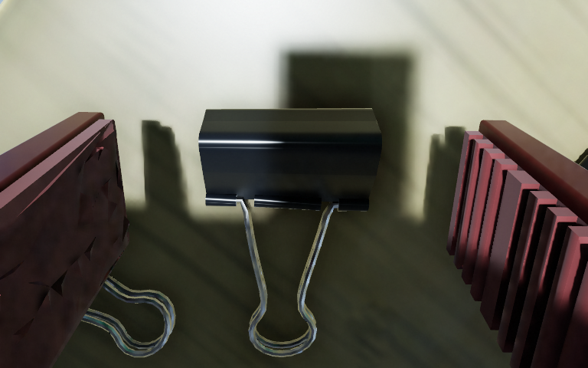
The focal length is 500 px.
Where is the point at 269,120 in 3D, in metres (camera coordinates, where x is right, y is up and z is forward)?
(-0.004, 0.012, 0.093)

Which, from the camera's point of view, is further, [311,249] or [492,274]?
[311,249]

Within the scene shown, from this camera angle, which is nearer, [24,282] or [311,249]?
[24,282]

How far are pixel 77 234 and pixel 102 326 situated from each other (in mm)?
54

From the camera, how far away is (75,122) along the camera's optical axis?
0.069 meters

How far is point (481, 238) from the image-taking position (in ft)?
0.217

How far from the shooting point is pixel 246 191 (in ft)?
0.329

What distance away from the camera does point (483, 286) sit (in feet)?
0.218

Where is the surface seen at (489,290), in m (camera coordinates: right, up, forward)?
(0.025, -0.013, 0.063)

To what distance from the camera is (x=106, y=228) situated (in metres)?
0.071

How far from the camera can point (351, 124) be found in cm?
9.1

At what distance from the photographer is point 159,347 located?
10.8cm

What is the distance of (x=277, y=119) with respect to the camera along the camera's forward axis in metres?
0.093

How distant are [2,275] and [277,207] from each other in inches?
2.38

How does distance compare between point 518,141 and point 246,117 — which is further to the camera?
point 246,117

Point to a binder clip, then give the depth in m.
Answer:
(288, 161), 0.091 m
